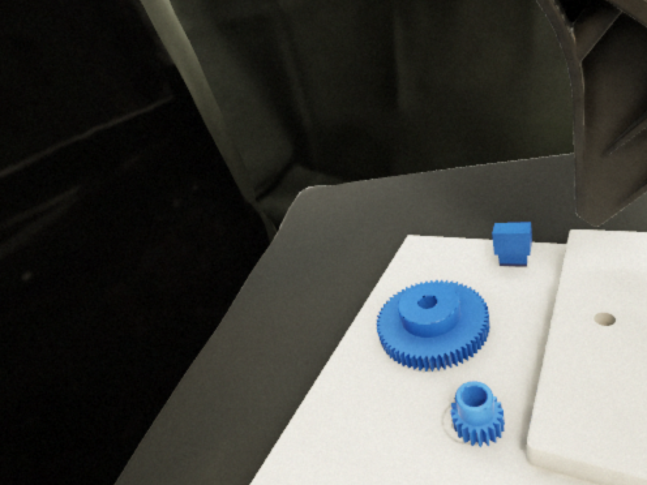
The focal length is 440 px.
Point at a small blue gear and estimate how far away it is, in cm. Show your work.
Location: (470, 417)
Opposite edges: (470, 380), (483, 441)
Span in the image = √((483 − 470)² + (441 − 380)²) = 62 px
Real span ≈ 2.6 cm
Distance = focal length × real span ÷ span in the image = 440 × 2.6 ÷ 62 = 18.5 cm
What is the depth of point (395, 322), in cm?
24.6
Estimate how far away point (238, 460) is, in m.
0.219
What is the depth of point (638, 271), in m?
0.227
